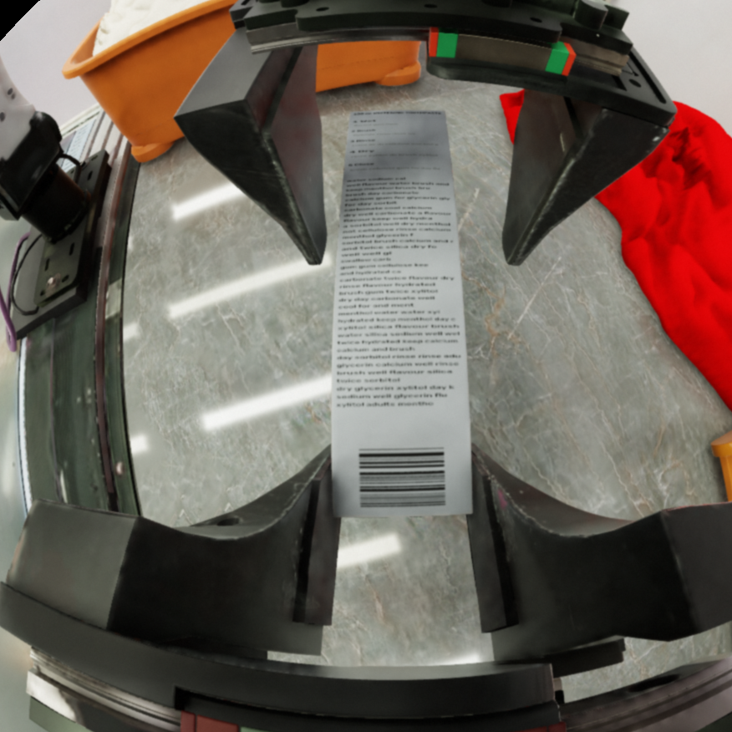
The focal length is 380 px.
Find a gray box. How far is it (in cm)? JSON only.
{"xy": [399, 461], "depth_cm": 11.4}
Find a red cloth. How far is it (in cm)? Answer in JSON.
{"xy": [669, 203], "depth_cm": 25.4}
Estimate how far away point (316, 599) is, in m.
0.091
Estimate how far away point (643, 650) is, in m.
0.230
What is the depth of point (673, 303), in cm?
26.0
